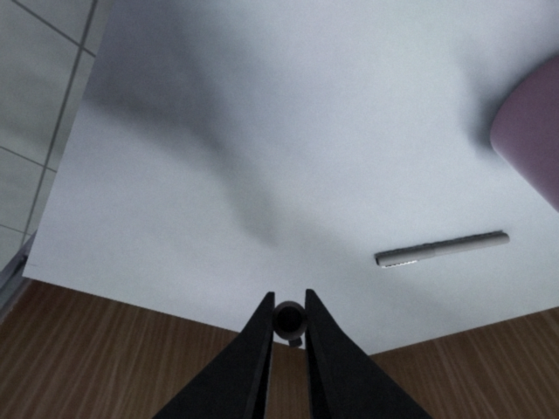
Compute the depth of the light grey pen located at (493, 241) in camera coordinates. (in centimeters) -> 27.2 cm.
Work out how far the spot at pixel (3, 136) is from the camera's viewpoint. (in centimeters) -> 97.8 cm.
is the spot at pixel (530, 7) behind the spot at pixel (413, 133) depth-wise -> No.
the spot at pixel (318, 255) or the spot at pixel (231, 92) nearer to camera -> The spot at pixel (231, 92).
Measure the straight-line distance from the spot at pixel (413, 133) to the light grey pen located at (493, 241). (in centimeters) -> 18.1 cm.
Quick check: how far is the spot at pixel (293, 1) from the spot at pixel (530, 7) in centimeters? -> 13.0 cm.
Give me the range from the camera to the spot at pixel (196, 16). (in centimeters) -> 13.5 cm.
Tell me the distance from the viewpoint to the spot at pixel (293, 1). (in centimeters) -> 13.2 cm.
